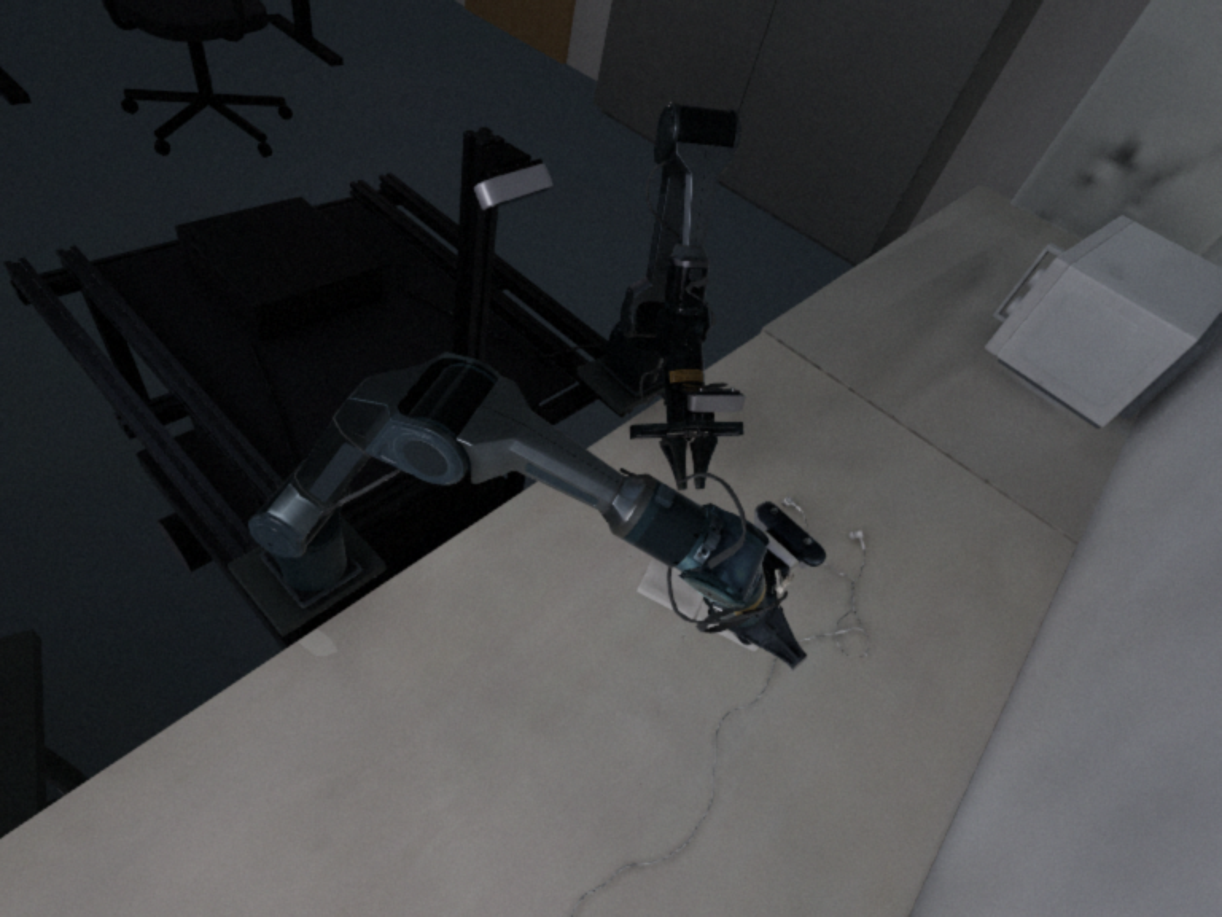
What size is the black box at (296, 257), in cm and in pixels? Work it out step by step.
Real size: about 24.6 cm
Endpoints: (210, 286), (351, 239)
Size in pixels = sqrt((351 - 210)^2 + (286 - 239)^2) = 149 px
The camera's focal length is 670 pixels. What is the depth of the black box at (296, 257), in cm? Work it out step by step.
Distance = focal length * real size / size in pixels = 670 * 24.6 / 149 = 110.6 cm
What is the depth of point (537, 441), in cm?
52.2
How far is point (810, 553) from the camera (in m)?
0.648
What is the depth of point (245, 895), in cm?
62.8
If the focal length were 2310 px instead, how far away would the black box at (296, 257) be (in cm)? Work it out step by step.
Distance = focal length * real size / size in pixels = 2310 * 24.6 / 149 = 381.4 cm
